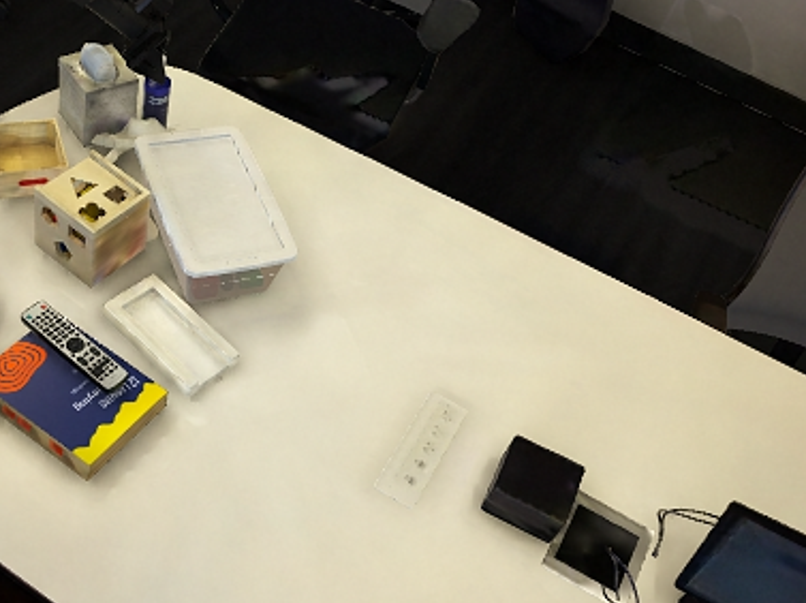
Please report the distance between the lens and the wooden toy box @ (101, 253). I need it in m. Roughly is fine. Reply in plain English. It's roughly 1.8 m from the lens.
For my lab report, what is the width of the wooden toy box @ (101, 253), in m? Roughly is fine. Reply in plain English. I'd put it at 0.2 m.
